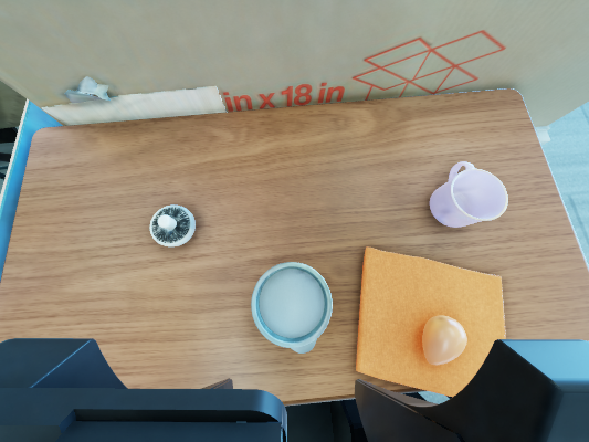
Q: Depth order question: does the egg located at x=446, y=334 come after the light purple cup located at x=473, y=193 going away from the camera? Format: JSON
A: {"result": false}
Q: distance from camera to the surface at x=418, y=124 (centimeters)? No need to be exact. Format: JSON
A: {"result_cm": 29}
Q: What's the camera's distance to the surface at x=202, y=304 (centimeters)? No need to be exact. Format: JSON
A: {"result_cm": 23}
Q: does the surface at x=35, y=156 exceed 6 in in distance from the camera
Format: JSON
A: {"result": true}
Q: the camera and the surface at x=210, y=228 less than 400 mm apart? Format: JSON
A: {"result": true}
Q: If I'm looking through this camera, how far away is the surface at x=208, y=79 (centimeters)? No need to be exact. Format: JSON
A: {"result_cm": 24}
